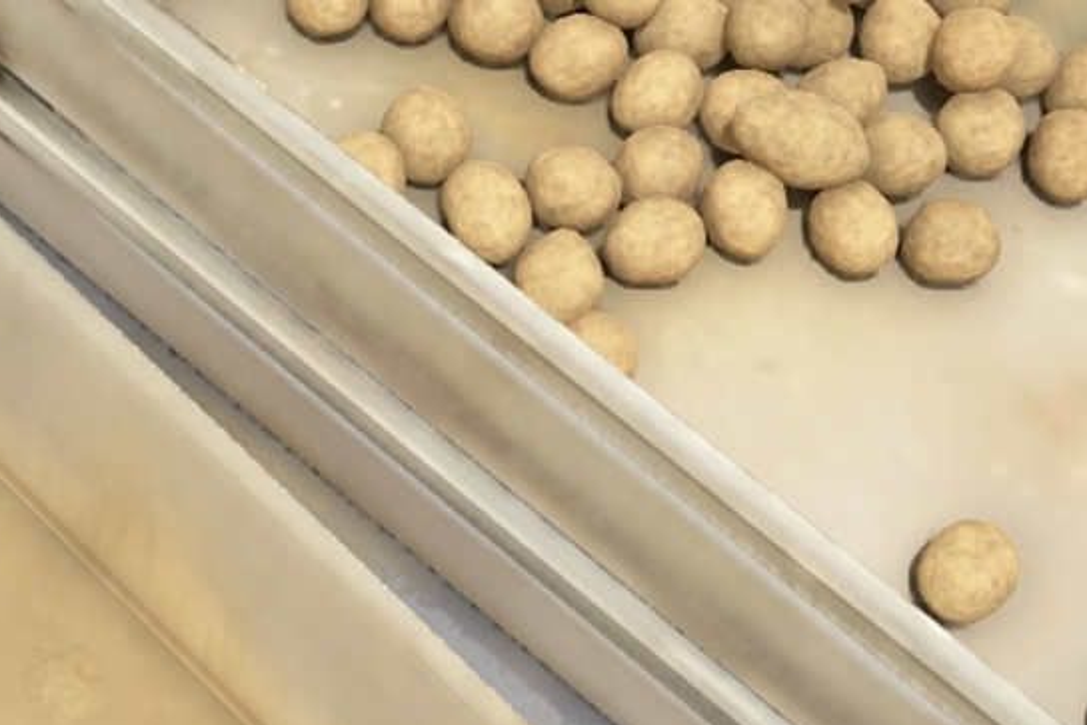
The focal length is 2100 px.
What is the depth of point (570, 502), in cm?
59.6
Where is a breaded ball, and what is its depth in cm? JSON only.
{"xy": [836, 142], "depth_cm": 63.9}
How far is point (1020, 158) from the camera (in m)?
0.689
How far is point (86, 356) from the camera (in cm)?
60.5
